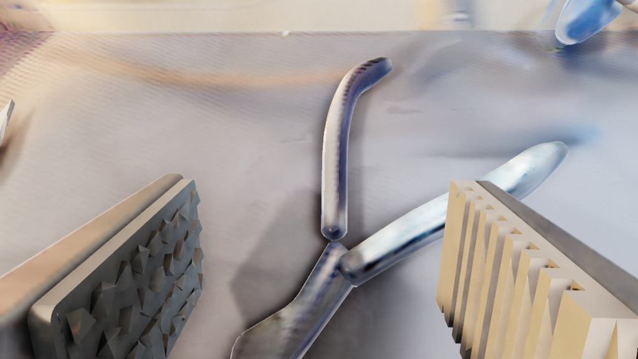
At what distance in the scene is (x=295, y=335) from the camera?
0.248ft

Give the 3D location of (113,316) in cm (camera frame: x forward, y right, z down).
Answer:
(4.3, -2.2, 1.5)

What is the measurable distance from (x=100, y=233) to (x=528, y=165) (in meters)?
0.094

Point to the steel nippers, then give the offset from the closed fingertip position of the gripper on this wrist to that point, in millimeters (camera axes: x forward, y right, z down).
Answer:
[388,249], offset (13, 14, 4)

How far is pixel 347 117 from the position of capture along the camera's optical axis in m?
0.112

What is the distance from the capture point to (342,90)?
0.118 m

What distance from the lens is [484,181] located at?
6.8 centimetres

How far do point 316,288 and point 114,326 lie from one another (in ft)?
0.147

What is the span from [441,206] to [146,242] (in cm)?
6.4

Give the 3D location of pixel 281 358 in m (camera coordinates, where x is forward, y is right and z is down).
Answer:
(0.073, -0.007, 0.033)

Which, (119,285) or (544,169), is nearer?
(119,285)

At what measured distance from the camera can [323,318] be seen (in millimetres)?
78

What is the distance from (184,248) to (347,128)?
62 millimetres

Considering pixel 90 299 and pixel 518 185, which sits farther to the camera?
pixel 518 185

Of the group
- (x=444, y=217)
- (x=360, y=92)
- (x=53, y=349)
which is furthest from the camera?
(x=360, y=92)

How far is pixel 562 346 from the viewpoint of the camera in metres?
0.036

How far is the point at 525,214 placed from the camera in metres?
0.054

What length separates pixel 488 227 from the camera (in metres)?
0.054
